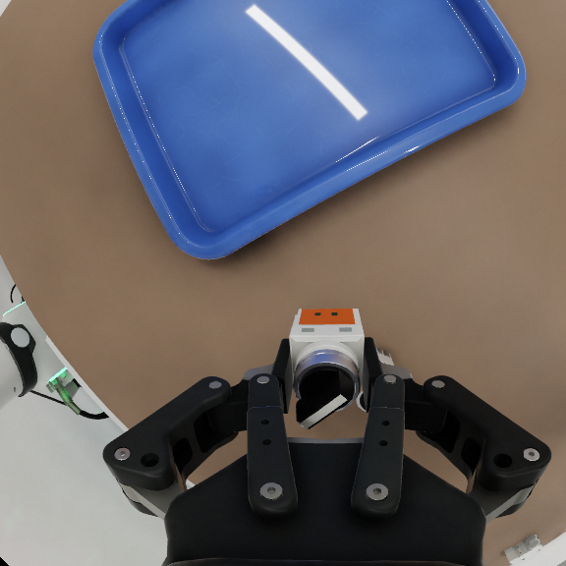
Find the gripper displacement, left-right and up-down in the camera view, that aligns it with the blue tray at 192,63. (Unit: centimetres) No need to be exact.
=> 12 cm to the left / 20 cm up
How much approach distance remains between the fingertips and the blue tray at 192,63 (centimetres)? No need to be exact.
=> 10 cm
